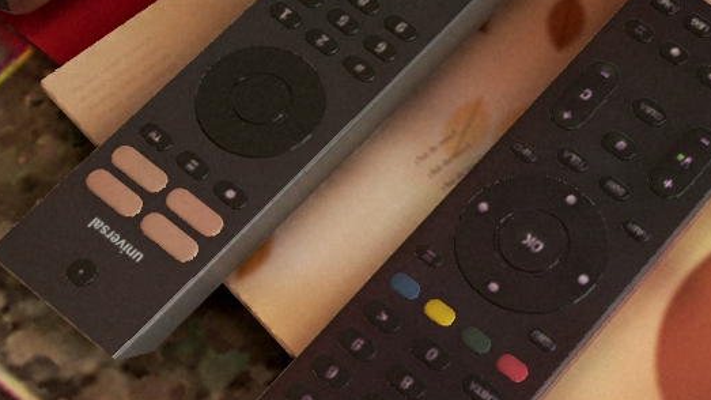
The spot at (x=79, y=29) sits 47.3 cm from the camera.
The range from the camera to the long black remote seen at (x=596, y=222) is 41.2 cm.
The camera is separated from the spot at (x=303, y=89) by 43.2 cm.
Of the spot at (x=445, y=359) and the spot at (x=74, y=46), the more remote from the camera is the spot at (x=74, y=46).
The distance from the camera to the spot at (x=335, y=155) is 43.1 cm.
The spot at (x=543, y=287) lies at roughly 40.5 cm from the camera.
